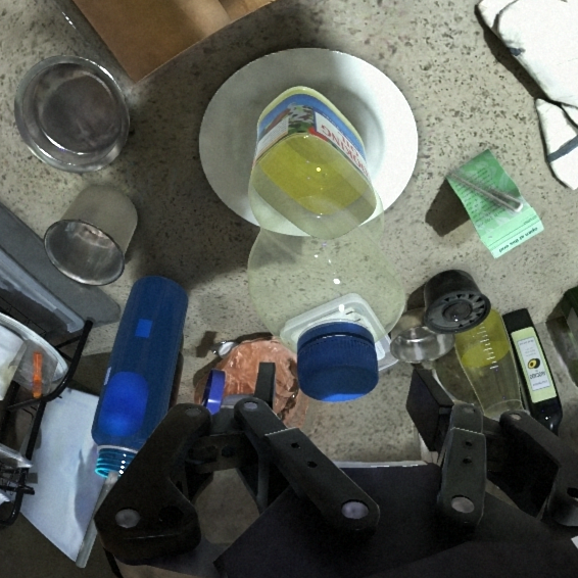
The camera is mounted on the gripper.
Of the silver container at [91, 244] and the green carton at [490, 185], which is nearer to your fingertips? the green carton
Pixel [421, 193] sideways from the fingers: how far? right: 13.5 cm
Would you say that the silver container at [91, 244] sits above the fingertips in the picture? yes
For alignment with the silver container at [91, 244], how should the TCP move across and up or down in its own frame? left: 28.2 cm, then up: 4.5 cm
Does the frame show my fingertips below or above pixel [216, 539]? above
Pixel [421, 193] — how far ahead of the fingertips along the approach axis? about 27.4 cm
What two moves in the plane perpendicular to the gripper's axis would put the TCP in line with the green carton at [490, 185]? right: 18.1 cm, then up: 11.1 cm
